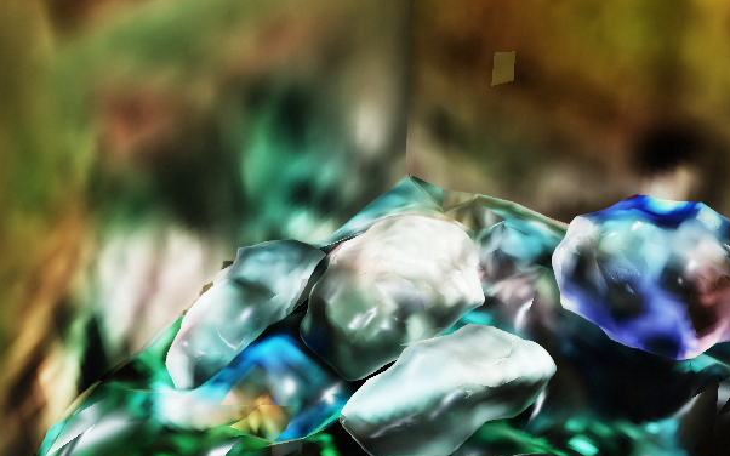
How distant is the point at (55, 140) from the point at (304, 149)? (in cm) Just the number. 12.2
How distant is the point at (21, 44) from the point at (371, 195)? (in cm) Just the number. 20.9
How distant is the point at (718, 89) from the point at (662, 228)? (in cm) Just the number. 5.3
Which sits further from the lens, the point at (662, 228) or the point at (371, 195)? point at (371, 195)
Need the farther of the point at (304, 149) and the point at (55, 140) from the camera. point at (304, 149)
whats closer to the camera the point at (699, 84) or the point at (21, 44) point at (21, 44)
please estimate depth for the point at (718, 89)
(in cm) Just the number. 45.2
